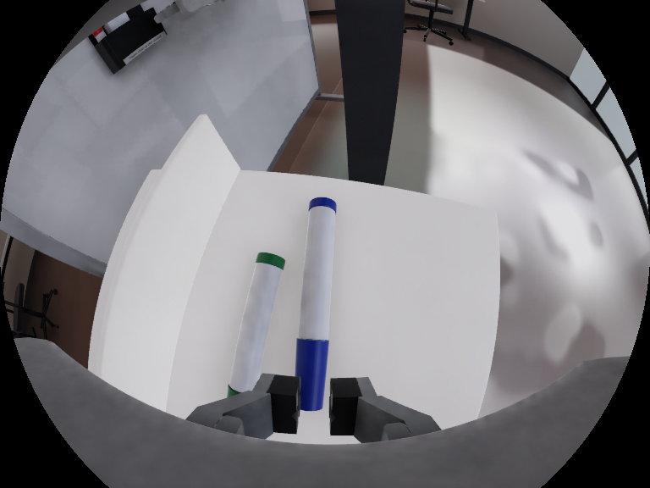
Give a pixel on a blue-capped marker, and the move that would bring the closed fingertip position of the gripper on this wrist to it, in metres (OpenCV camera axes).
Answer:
[322,214], offset (0.003, -0.077, 0.063)

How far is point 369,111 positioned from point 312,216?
1.761 ft

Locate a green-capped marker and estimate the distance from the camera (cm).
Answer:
(270, 265), 13.2 cm

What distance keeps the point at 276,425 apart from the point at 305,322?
6.4 centimetres

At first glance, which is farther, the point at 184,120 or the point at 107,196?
the point at 184,120

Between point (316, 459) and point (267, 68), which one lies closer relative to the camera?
point (316, 459)

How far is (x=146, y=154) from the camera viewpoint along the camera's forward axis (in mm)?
337

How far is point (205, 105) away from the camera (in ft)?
1.436

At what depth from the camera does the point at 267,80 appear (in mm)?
628

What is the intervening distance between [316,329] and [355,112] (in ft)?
1.982

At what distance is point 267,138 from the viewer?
76.9cm

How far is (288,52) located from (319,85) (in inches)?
15.91

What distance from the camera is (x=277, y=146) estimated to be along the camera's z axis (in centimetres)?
85.4

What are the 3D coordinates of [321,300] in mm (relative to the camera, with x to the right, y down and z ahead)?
(-2, 31, 122)

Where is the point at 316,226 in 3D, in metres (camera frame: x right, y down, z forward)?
(-0.005, -0.011, 0.137)

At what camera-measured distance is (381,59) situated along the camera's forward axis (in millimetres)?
376

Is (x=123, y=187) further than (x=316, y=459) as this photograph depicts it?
Yes

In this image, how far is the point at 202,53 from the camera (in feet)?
1.135

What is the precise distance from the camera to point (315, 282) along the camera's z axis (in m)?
0.124
